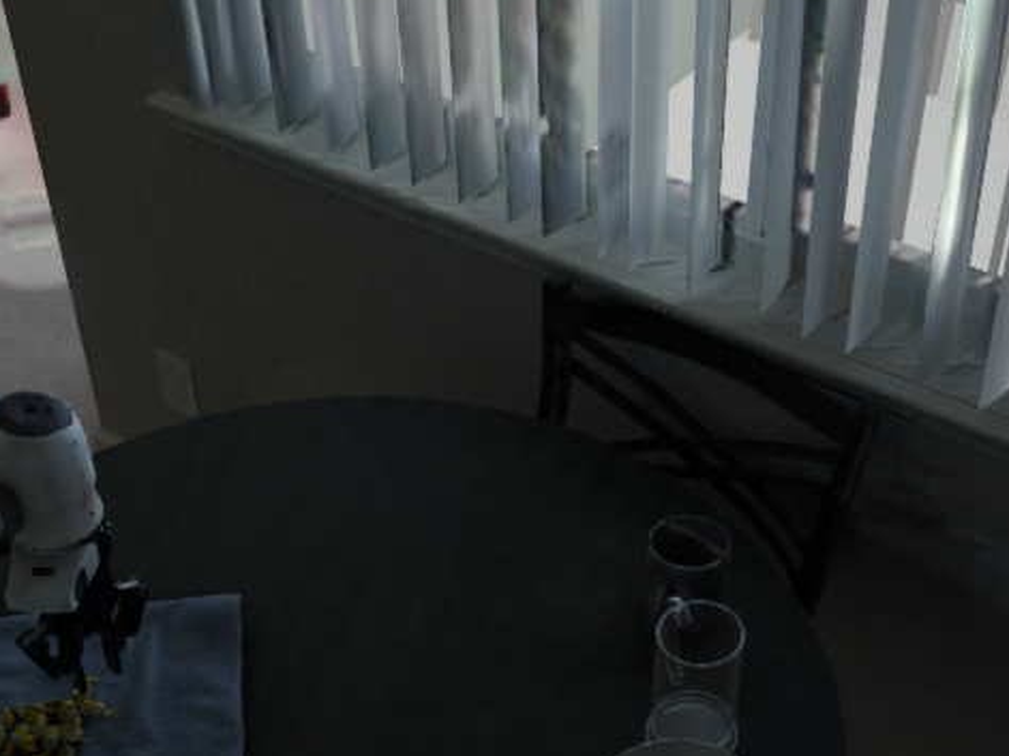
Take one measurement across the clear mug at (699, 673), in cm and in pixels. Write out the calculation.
Actual size ≈ 8.2 cm
Opposite edges: (653, 668), (738, 678)
Size in the image = √((738 - 653)² + (678 - 668)²) = 86 px
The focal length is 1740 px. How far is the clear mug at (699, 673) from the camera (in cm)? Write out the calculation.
Distance from the camera = focal length × actual size / size in the image = 1740 × 8.2 / 86 = 165.9 cm
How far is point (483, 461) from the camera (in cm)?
211.8
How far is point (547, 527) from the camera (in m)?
2.028
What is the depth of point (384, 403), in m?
2.205
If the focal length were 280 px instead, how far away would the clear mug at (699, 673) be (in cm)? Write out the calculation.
Distance from the camera = focal length × actual size / size in the image = 280 × 8.2 / 86 = 26.7 cm
